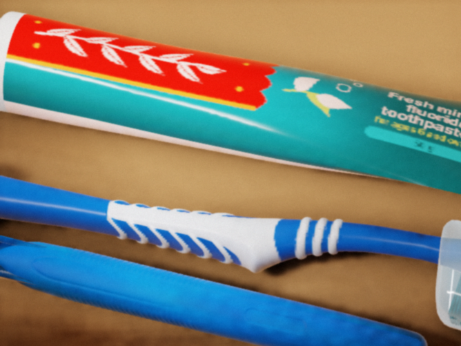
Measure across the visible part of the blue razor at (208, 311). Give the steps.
Real span ≈ 1.1 cm
Opposite edges: (204, 332), (216, 282)
Apparent span = √((216 - 204)² + (332 - 282)²) = 51 px
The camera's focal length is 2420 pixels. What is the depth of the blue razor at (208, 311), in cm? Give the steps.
Distance from the camera = focal length · real span / apparent span = 2420 · 1.1 / 51 = 52.2 cm
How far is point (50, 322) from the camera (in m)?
0.52
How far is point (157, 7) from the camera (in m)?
0.55
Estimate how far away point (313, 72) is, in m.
0.53
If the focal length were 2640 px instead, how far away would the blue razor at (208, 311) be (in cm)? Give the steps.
Distance from the camera = focal length · real span / apparent span = 2640 · 1.1 / 51 = 56.9 cm
